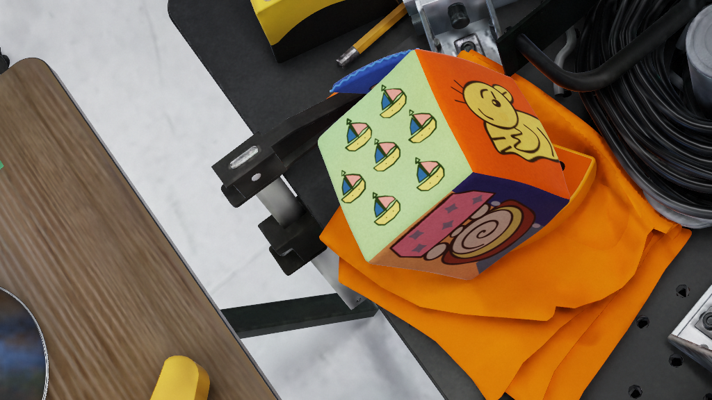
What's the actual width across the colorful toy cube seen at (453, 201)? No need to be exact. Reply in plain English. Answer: My estimate is 0.11 metres.
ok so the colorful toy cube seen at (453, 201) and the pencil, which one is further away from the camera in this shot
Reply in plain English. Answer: That would be the pencil.
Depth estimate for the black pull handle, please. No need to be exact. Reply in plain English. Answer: Looks like 0.68 metres.
